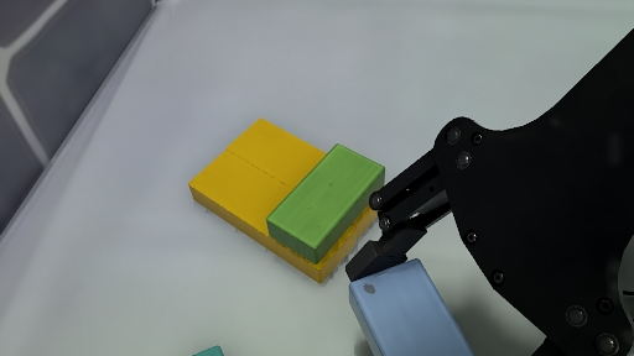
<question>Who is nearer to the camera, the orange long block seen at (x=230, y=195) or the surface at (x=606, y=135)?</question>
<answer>The surface at (x=606, y=135)</answer>
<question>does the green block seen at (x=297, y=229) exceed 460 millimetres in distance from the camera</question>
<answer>Nope</answer>
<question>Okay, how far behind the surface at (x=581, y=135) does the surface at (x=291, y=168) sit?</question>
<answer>154 millimetres</answer>
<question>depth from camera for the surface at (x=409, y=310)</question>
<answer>222 millimetres</answer>
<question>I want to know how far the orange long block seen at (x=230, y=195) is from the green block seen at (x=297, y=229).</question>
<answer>51 millimetres</answer>
